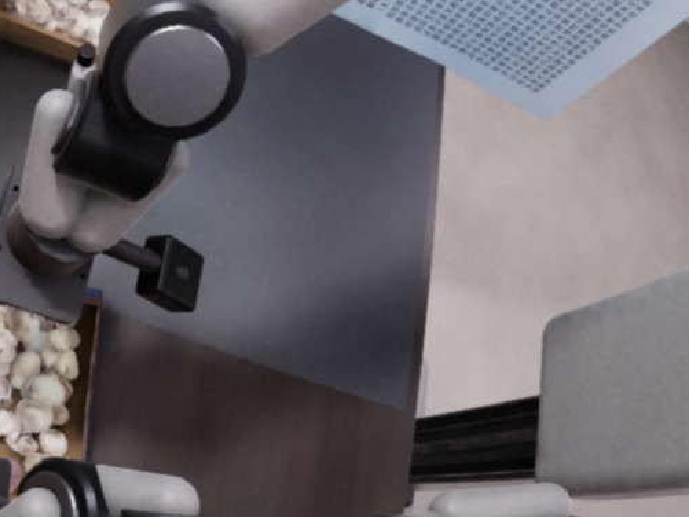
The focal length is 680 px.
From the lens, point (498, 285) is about 175.2 cm away.
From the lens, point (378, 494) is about 63.1 cm away.
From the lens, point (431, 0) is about 73.9 cm away.
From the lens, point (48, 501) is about 28.8 cm away.
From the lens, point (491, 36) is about 77.4 cm away.
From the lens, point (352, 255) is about 69.5 cm away.
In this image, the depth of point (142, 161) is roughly 32.0 cm.
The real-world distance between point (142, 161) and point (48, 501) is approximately 17.0 cm.
